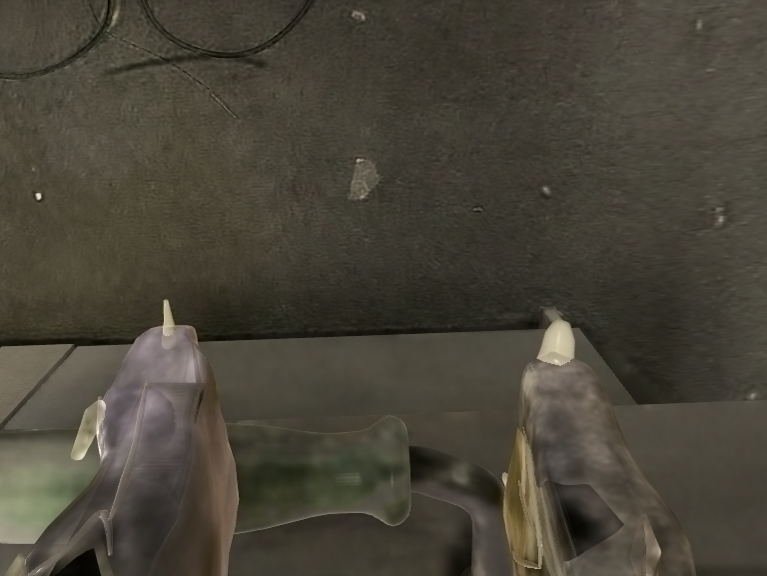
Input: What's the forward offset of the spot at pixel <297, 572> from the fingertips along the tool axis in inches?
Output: about 1.0 inches
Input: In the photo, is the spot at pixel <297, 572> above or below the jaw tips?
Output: below
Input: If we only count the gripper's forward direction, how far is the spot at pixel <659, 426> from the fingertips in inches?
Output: about 3.0 inches
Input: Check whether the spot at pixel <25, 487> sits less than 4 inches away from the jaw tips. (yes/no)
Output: yes
